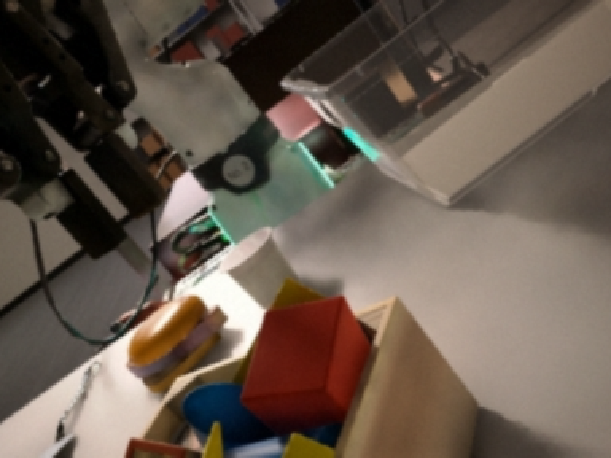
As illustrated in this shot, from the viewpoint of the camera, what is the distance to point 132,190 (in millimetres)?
308

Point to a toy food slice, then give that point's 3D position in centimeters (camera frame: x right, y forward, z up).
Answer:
[163, 382], at (-10.5, 50.5, -11.3)

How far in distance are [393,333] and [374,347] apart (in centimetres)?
1.2

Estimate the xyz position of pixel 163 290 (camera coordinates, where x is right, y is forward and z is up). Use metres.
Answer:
(-0.237, 1.144, -0.102)

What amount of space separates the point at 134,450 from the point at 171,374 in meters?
0.248

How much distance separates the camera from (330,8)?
150.8cm

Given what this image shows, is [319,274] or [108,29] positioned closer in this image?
[108,29]

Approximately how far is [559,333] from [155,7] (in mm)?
610

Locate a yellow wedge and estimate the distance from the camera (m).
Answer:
(215, 452), 0.218 m

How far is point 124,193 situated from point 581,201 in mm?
230

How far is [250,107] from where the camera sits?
81.7 centimetres

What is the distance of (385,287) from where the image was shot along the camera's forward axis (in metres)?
0.420

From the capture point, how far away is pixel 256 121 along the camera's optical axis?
2.659ft

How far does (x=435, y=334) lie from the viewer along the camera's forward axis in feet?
1.130

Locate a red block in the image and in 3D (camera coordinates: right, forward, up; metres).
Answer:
[301,368], at (-0.001, 0.225, -0.045)

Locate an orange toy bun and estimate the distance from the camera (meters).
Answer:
(166, 322), 0.511 meters

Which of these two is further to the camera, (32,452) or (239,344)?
(32,452)

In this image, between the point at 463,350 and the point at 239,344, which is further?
the point at 239,344

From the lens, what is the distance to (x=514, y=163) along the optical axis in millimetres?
448

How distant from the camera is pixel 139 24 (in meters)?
0.753

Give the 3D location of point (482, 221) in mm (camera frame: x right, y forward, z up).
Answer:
(105, 410, 4)
